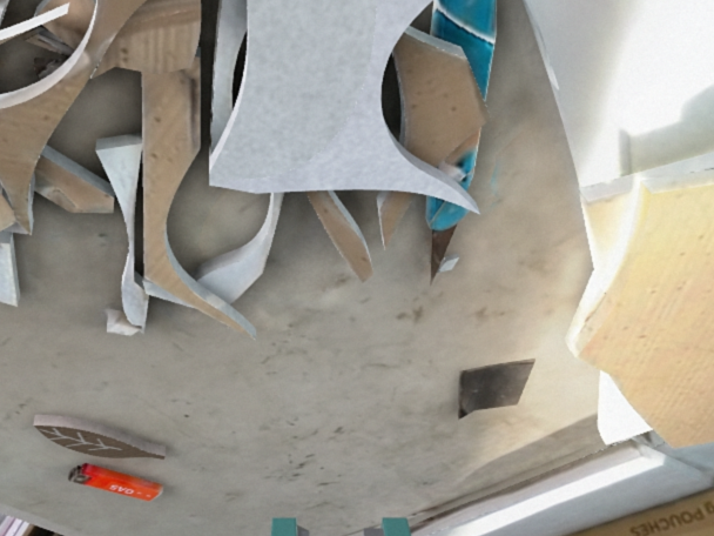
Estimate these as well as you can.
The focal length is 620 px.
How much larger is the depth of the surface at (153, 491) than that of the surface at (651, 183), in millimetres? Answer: That's about 232 mm.
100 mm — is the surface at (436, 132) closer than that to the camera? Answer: no
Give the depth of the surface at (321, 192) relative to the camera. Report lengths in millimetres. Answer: Somewhere near 314 mm.
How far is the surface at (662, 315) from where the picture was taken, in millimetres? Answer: Around 395 mm.
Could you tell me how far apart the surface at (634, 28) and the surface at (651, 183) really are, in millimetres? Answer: That's roughly 72 mm.
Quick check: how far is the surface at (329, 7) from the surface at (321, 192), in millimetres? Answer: Straight line: 101 mm.
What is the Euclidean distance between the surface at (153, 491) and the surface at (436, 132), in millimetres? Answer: That's roughly 427 mm.
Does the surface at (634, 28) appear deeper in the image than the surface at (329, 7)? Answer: yes
